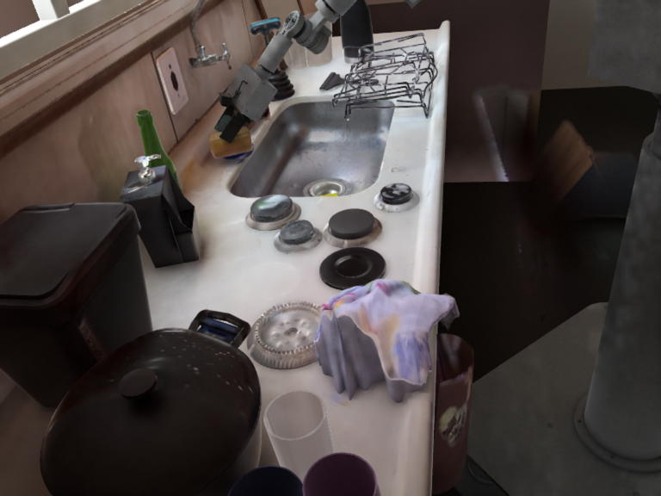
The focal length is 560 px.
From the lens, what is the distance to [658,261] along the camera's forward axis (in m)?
0.806

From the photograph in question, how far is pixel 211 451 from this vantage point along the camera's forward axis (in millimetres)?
536

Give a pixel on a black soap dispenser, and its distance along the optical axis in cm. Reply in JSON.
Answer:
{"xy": [168, 245], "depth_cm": 97.2}

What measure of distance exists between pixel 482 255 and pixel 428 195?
1315 mm

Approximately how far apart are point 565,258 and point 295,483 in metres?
1.916

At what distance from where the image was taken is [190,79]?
1.324 m

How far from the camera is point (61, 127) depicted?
0.896m

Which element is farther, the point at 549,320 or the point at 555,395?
the point at 549,320

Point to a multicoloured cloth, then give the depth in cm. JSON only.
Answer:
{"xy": [398, 352], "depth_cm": 68.6}

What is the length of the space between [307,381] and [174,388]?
212 mm

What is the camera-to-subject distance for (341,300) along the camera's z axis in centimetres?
74.2

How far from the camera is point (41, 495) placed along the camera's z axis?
0.655m

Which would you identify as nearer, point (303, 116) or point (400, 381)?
point (400, 381)

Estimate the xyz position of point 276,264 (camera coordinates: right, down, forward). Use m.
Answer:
(-0.093, 0.029, 0.970)

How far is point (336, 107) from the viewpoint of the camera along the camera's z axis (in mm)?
1629

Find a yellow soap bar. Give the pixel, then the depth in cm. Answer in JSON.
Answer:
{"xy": [235, 148], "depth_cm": 129.0}

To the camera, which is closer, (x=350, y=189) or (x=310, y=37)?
(x=310, y=37)

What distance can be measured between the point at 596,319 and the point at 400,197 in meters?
0.649

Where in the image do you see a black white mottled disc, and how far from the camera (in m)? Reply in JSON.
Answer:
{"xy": [401, 197], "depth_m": 1.059}

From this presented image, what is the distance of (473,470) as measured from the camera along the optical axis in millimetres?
1240

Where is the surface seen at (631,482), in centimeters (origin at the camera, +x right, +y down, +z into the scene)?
(54.7, 42.6, 101.9)
